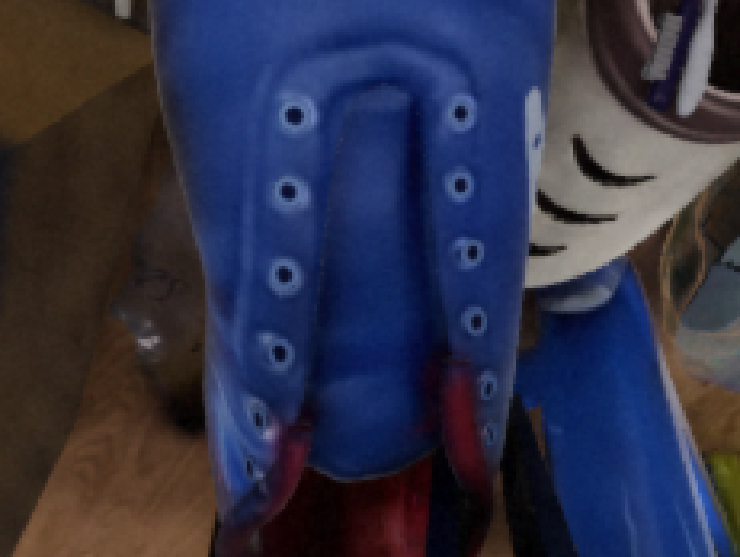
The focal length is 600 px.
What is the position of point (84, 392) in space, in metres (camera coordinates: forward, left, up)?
(0.461, 0.194, -0.074)

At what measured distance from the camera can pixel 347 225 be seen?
0.122 metres

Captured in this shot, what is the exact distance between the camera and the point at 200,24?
0.370 ft

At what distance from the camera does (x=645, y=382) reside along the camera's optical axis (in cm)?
27.6

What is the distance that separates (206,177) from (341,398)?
5.4 cm

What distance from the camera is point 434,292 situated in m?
0.131

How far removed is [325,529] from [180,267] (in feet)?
0.699

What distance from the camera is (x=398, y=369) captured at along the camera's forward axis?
133 millimetres

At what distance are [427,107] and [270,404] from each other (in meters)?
0.067

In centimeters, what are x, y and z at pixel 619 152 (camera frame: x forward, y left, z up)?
(20.1, -9.2, 4.7)

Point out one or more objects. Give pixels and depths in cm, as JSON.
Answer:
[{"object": "toothbrush", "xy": [667, 59], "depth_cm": 16.0}]

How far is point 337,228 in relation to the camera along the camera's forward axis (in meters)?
0.121

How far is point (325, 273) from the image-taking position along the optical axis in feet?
0.402

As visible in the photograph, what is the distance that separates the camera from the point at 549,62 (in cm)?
13.3
